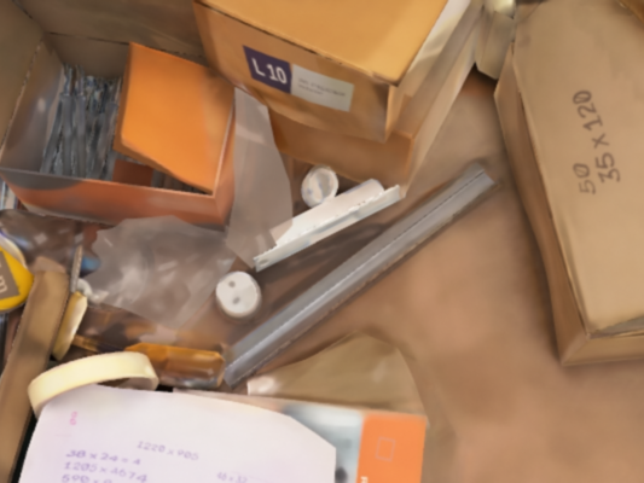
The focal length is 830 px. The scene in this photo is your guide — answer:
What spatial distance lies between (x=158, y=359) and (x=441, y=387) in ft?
0.678

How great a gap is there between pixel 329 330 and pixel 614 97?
262 mm

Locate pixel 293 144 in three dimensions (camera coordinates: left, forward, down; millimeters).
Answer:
(23, 671, -78)

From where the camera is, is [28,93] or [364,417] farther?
[28,93]

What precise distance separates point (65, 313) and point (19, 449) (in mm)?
106

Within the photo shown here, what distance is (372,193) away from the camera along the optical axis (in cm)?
65.5

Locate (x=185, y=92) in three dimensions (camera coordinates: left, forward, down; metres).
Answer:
(0.099, 0.604, -0.108)

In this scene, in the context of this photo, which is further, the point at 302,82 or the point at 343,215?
the point at 343,215

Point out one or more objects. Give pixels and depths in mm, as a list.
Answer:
- cream masking tape roll (104, 367): 535 mm
- crumpled translucent wrapper (160, 259): 641 mm
- brown wooden stick (28, 341): 589 mm
- beige translucent sheet (366, 368): 589 mm
- grey strip (411, 233): 657 mm

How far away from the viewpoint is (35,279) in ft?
2.006

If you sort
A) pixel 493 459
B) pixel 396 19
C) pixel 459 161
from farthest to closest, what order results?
1. pixel 459 161
2. pixel 493 459
3. pixel 396 19

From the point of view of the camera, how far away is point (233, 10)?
1.750ft

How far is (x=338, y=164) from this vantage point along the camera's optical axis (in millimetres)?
667

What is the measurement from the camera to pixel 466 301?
63.7cm

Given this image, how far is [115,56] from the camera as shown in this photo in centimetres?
65.6

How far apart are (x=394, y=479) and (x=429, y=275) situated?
0.164 m

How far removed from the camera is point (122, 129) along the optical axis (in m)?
0.571

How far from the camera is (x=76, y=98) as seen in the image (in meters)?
0.667
